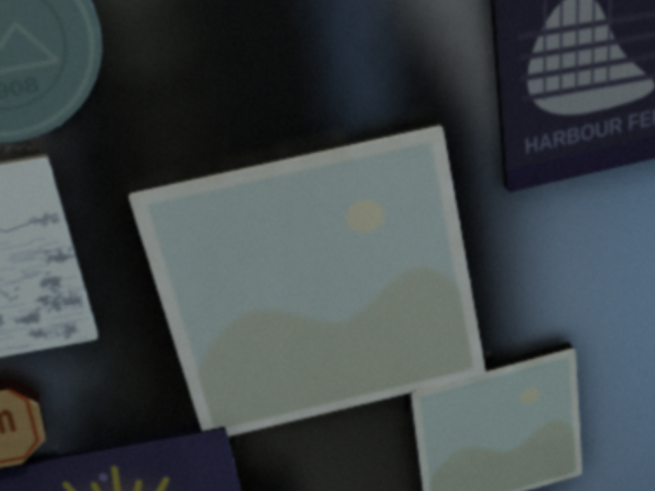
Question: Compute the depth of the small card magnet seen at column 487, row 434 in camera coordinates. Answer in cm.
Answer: The scene depth at the small card magnet seen at column 487, row 434 is 50.8 cm.

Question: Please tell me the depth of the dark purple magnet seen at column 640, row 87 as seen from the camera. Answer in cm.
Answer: The distance from the camera to the dark purple magnet seen at column 640, row 87 is 46.2 cm.

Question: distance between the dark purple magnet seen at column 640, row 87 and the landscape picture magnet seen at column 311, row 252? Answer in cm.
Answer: A string stretched from the dark purple magnet seen at column 640, row 87 to the landscape picture magnet seen at column 311, row 252 would measure 11.6 cm.

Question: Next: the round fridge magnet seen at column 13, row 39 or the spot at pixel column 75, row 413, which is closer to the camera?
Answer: For the round fridge magnet seen at column 13, row 39 versus the spot at pixel column 75, row 413, closer to the camera is the round fridge magnet seen at column 13, row 39.

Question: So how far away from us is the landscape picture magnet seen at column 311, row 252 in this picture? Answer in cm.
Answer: The estimated depth of the landscape picture magnet seen at column 311, row 252 from the camera is 45.8 cm.

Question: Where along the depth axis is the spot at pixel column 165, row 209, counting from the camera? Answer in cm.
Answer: The picture puts the spot at pixel column 165, row 209 at a depth of 44.1 cm.

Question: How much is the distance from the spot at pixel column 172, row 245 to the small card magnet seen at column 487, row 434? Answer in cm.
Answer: The spot at pixel column 172, row 245 and the small card magnet seen at column 487, row 434 are 13.6 cm apart.

